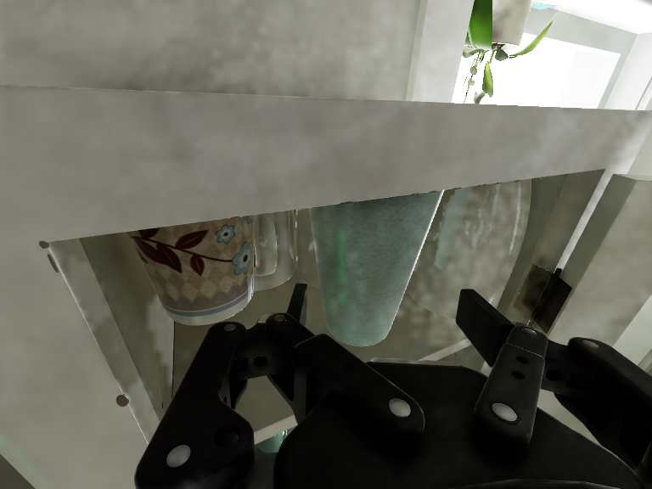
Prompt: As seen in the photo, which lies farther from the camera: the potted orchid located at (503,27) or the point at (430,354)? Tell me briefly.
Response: I'd go with the potted orchid located at (503,27).

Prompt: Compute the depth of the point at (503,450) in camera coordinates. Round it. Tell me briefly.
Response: Roughly 0.06 metres.

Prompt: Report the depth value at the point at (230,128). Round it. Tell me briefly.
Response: 0.08 metres from the camera.

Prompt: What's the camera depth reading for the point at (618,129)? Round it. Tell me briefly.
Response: It's about 0.18 metres away.

